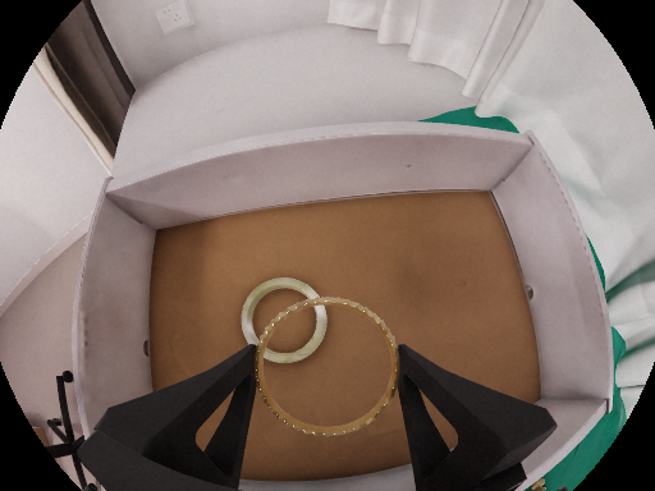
Operator: Check whether the distance from the camera to the jade bangle at column 310, row 293 is below 31 centimeters. Write 1 for yes and 0 for no.
Robot: 1
Operator: Check whether the distance from the camera to pixel column 358, row 187 is below 16 centimeters. Write 1 for yes and 0 for no.
Robot: 0
Operator: Check whether the distance from the camera to the gold bangle at column 279, row 317 is below 13 centimeters. Write 1 for yes and 0 for no.
Robot: 1
Operator: Check whether the distance from the camera to pixel column 216, row 391 is below 10 centimeters. Write 1 for yes and 0 for no.
Robot: 1
Operator: Check whether the distance from the camera to pixel column 210, row 83 is below 19 centimeters. Write 1 for yes and 0 for no.
Robot: 0
Operator: Check whether the distance from the camera to pixel column 257, row 205 is below 60 centimeters. Write 1 for yes and 0 for no.
Robot: 1
Operator: So how far away from us is pixel column 440, row 85 in this picture? Tell me briefly.
Robot: That's 39.5 centimeters.
Operator: Which is the more faraway one, pixel column 95, row 197 or pixel column 270, row 386? Tell me briefly.
Robot: Pixel column 95, row 197 is farther.
